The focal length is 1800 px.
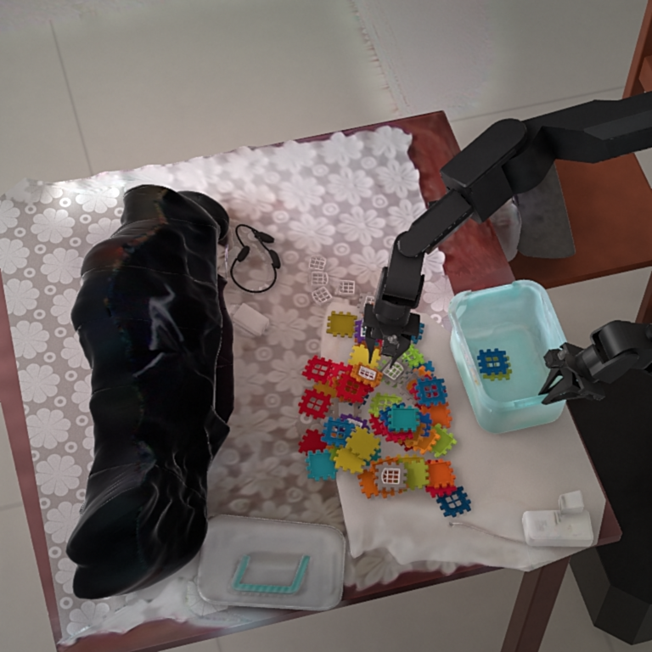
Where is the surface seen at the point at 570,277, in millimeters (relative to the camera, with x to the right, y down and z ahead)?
(517, -103, 3812)

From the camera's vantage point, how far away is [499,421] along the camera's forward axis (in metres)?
3.211

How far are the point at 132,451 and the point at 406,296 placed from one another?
0.550m

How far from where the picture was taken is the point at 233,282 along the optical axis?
3.413 m

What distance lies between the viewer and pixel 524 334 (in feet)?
11.072

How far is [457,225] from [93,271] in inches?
25.20

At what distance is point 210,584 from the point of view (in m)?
3.060

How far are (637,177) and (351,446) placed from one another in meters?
1.142

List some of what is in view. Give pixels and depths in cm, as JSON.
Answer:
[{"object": "clear plastic lid", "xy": [267, 549], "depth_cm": 310.1}, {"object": "black looped cable", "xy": [261, 235], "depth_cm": 345.8}, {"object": "yellow waffle block", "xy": [338, 323], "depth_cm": 337.2}, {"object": "orange waffle block", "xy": [359, 367], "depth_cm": 329.0}, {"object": "white power strip", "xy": [548, 522], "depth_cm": 312.9}]

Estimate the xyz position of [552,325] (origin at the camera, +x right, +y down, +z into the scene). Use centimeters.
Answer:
(41.0, -0.1, 325.8)

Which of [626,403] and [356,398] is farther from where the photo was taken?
[626,403]

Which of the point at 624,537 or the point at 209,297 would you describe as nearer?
the point at 209,297

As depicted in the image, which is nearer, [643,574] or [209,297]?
[209,297]

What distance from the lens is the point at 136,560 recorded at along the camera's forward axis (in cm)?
295.5

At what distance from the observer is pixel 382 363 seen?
3.312 meters

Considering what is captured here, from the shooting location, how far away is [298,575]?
307.0 cm

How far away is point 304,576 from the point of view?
121.08 inches

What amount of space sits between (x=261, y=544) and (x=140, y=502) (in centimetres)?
28.4
